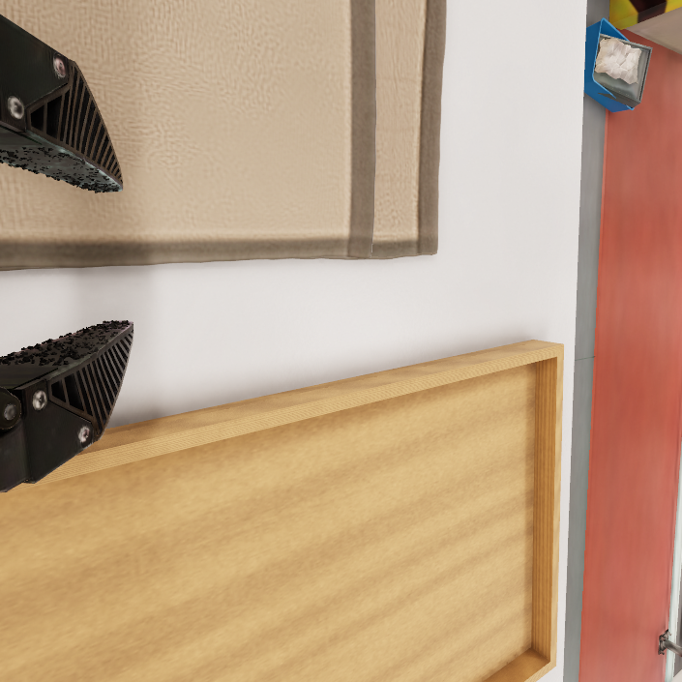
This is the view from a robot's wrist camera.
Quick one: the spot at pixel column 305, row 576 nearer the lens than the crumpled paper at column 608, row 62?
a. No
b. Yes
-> b
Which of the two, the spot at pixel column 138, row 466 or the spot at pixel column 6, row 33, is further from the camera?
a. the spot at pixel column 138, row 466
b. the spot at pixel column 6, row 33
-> a
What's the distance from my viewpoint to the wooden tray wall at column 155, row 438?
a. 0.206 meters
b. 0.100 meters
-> a
